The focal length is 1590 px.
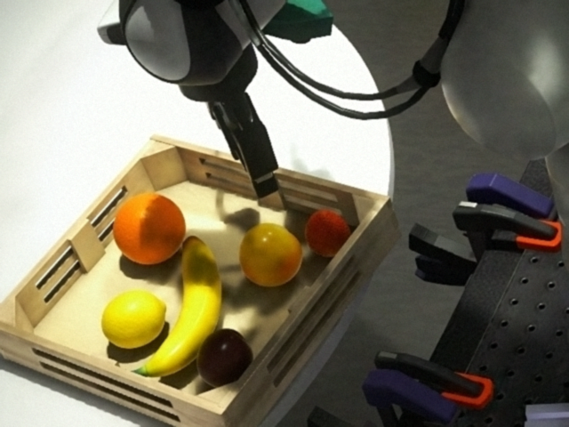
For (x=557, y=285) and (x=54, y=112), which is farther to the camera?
(x=54, y=112)

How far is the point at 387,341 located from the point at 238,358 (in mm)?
1065

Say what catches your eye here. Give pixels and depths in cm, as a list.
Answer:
- large orange fruit (154, 232): 155.1 cm
- yellow banana (178, 355): 144.3 cm
- small red fruit (331, 230): 150.3 cm
- yellow lemon (124, 327): 148.1 cm

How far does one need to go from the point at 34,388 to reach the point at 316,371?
0.917 feet

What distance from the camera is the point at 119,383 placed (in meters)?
1.446

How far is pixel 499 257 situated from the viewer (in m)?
1.448

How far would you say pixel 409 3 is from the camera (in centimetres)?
307.5

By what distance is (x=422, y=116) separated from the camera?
282.0cm

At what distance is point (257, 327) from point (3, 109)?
54.2cm

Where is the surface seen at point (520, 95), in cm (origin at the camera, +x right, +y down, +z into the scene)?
(14.6, -7.3, 98.1)

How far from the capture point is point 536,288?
1.391 metres

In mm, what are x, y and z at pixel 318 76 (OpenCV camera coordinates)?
(38, -152, 1749)

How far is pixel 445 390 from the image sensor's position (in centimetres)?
135.5

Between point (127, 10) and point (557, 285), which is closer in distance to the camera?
point (127, 10)

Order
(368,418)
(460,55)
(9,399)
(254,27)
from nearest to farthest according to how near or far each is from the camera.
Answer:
1. (460,55)
2. (254,27)
3. (9,399)
4. (368,418)

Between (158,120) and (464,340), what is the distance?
1.742 ft

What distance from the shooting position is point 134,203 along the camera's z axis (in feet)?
5.131

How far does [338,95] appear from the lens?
109.3cm
